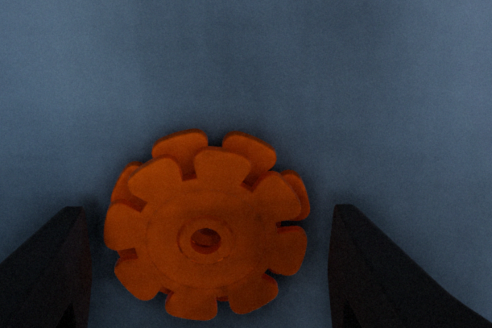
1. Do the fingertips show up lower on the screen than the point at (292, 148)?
yes
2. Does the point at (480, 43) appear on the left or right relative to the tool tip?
right
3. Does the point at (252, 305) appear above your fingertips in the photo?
no
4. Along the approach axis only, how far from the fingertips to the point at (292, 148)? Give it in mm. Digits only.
8
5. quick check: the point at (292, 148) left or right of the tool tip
right
